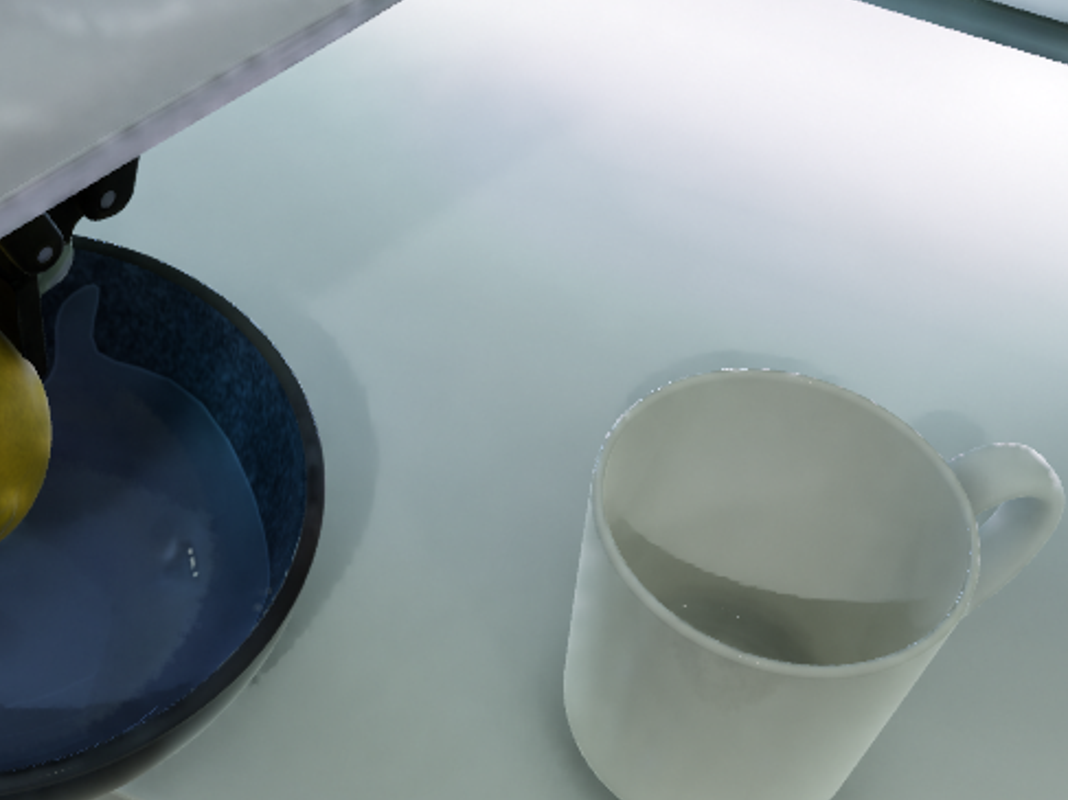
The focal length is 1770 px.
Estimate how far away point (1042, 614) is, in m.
0.527
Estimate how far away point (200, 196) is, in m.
0.635
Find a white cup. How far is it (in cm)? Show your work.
Position in the image: (827, 581)
Endpoints: (592, 767), (890, 412)
Apparent size = √((890 - 592)² + (767 - 412)²) = 463 px
True size ≈ 11.9 cm
Distance from the camera = focal length · true size / apparent size = 1770 · 11.9 / 463 = 45.5 cm
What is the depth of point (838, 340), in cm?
60.1
